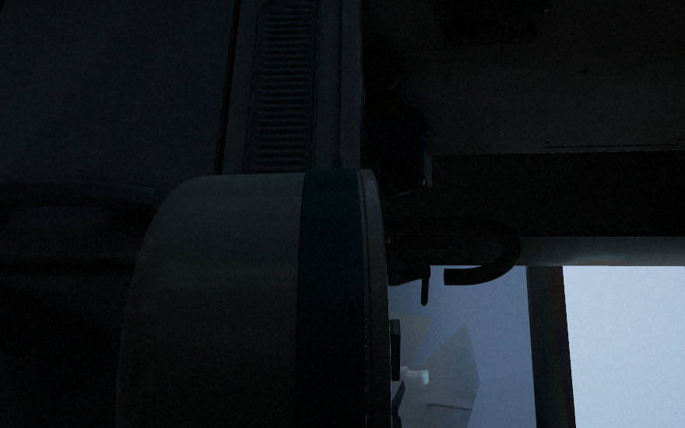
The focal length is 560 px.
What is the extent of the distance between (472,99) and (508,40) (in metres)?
0.108

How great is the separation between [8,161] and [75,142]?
0.045 m

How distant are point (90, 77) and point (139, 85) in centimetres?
3.8

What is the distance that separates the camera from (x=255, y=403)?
0.115 metres

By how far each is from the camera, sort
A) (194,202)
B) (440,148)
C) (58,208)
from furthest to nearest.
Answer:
(440,148) → (58,208) → (194,202)

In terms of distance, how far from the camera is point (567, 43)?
50.3cm

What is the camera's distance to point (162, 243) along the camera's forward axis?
5.16 inches

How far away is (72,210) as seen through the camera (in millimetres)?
349

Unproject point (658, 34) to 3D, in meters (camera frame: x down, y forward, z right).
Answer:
(-0.156, 0.492, 0.275)

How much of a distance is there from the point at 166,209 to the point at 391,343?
25.8cm

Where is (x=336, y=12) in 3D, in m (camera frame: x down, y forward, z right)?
(-0.146, 0.405, -0.004)

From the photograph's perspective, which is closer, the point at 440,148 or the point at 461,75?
the point at 461,75

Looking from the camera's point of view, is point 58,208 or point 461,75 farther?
point 461,75

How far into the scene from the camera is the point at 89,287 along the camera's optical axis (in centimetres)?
36.3

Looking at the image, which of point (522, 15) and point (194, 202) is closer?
point (194, 202)

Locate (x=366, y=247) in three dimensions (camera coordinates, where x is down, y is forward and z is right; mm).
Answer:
(8, 129, 6)

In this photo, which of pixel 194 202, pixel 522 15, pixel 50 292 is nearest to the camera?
pixel 194 202

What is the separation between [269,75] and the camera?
38.4cm

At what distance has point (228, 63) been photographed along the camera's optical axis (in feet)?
1.301

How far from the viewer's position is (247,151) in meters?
0.359

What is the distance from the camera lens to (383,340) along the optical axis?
0.384 ft

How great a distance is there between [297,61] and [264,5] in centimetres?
5.8

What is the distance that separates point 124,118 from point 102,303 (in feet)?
0.442
